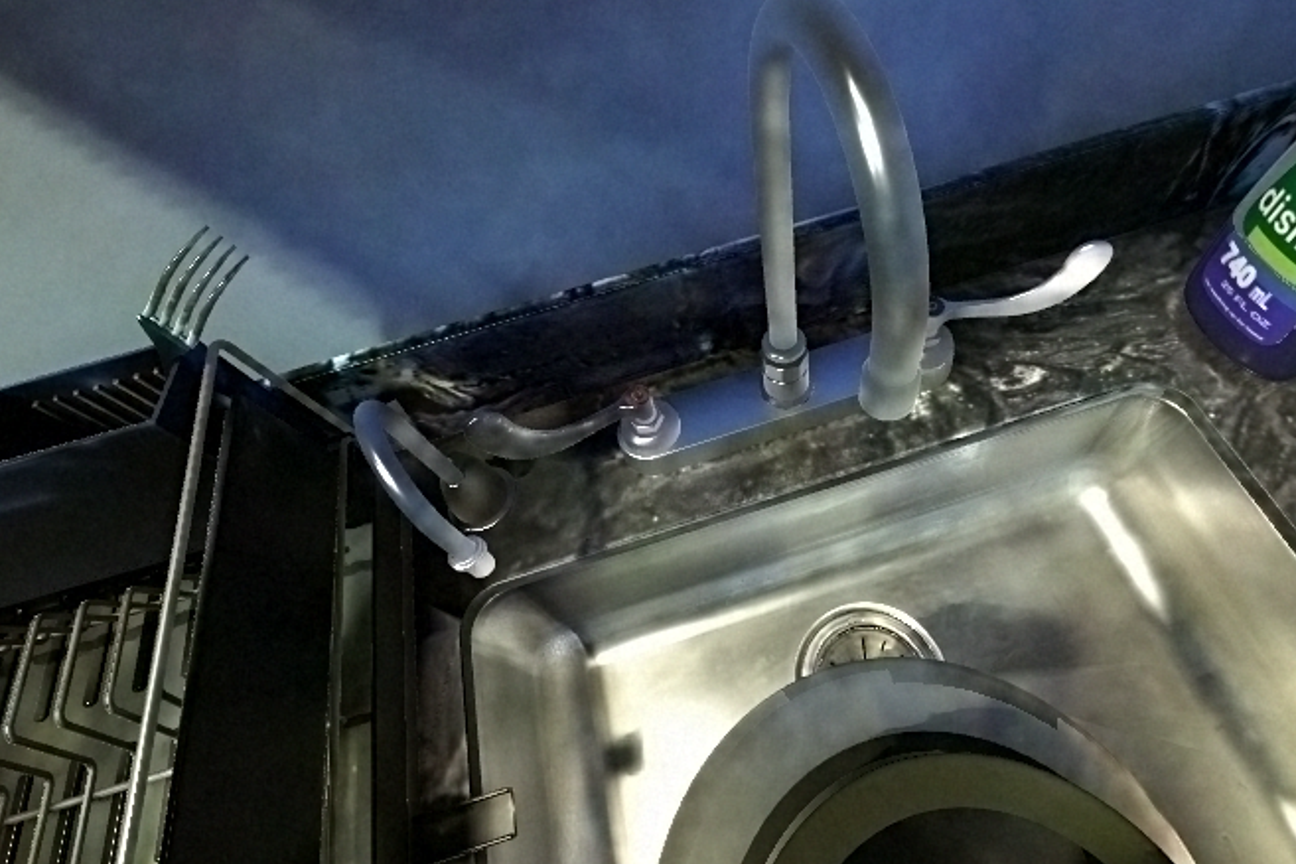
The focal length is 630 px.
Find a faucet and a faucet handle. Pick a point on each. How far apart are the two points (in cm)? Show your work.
Faucet: at (831, 381), depth ≈ 45.0 cm
Faucet handle: at (480, 427), depth ≈ 35.9 cm
Difference in the image plane ≈ 21.6 cm
Depth difference = 45.0 - 35.9 = 9.1 cm
Total distance = √(difference in the image plane² + depth difference²) = √(21.6² + 9.1²) = 23.4 cm
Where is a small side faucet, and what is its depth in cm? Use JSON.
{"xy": [476, 496], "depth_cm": 42.6}
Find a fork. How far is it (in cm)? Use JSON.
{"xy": [158, 334], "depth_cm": 29.5}
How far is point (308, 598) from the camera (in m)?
0.332
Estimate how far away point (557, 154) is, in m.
0.334
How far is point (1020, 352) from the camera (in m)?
0.472
